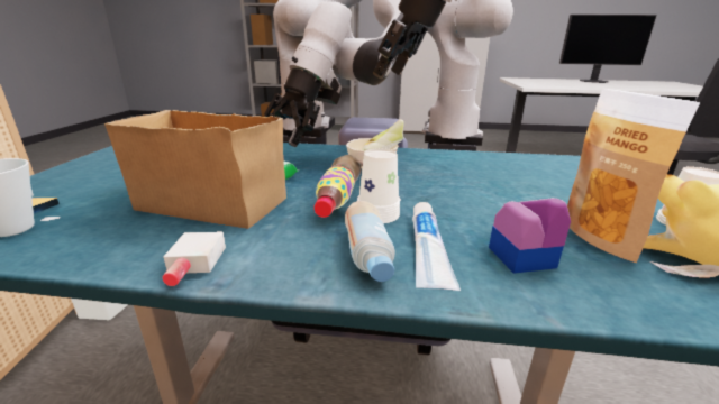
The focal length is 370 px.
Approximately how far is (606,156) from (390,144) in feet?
1.39

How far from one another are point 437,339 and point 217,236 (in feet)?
2.84

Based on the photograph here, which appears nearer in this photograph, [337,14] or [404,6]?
[404,6]

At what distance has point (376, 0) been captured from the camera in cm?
95.3

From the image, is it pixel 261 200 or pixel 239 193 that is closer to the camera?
pixel 239 193

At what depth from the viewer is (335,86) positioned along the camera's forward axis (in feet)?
2.84

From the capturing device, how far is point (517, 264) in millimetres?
495

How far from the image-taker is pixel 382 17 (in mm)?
958

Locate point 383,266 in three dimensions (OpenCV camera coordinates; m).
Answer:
(0.030, 0.079, 0.451)

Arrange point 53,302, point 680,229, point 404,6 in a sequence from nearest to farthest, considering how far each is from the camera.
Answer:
1. point 680,229
2. point 404,6
3. point 53,302

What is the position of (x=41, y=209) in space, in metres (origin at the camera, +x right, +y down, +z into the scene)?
(-0.572, 0.013, 0.659)

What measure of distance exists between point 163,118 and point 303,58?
309 millimetres

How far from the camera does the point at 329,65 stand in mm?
820

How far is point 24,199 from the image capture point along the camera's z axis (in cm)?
57.0

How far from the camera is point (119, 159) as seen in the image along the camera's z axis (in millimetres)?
623

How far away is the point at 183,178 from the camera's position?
1.968ft

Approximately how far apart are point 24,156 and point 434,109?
1367 millimetres
